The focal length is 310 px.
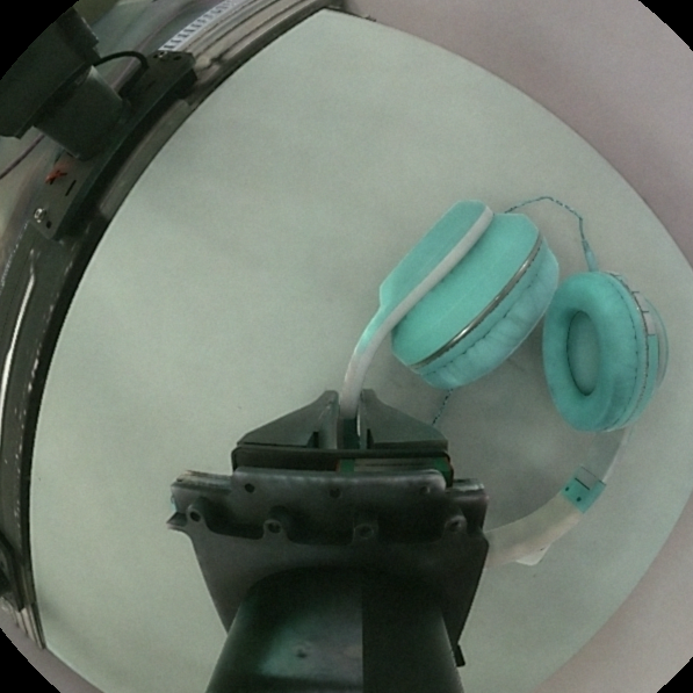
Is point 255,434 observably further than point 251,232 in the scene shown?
No

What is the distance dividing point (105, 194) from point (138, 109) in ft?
0.249

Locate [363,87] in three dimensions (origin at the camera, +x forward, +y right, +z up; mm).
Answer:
(189, 11, 208)

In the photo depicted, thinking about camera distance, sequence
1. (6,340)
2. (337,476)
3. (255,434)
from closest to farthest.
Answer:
(337,476)
(255,434)
(6,340)

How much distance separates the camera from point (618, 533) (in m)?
0.188

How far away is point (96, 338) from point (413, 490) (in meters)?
0.242

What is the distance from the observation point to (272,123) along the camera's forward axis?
18.8 cm

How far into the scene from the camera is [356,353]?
0.418ft

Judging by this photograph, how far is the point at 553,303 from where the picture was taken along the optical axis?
0.152 meters

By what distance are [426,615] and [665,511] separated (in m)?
0.413

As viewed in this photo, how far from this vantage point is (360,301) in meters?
0.187

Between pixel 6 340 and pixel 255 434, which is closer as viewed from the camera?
pixel 255 434

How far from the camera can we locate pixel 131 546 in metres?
0.183

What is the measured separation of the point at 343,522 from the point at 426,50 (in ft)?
1.149

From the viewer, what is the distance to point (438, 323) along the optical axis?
10.5 centimetres

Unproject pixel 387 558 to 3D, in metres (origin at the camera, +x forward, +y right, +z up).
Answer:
(0.059, 0.009, -0.048)

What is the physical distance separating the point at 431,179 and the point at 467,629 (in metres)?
0.380

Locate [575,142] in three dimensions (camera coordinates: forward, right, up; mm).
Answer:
(191, 212, 195)

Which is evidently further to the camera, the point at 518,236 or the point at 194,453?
the point at 194,453

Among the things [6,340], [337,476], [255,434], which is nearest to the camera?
[337,476]

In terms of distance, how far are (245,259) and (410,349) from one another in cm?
12.6

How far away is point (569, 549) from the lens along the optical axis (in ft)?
0.614

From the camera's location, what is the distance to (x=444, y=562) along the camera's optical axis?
0.058m
